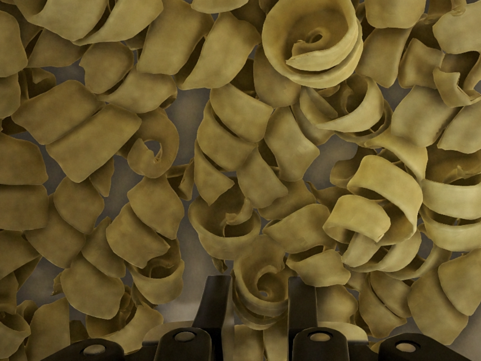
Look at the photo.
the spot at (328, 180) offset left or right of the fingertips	1.9 cm right.
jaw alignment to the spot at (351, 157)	2.6 cm right, then 4.3 cm up.
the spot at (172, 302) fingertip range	3.1 cm.
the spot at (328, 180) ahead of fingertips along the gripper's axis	1.0 cm.
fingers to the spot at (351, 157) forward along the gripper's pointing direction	0.9 cm.
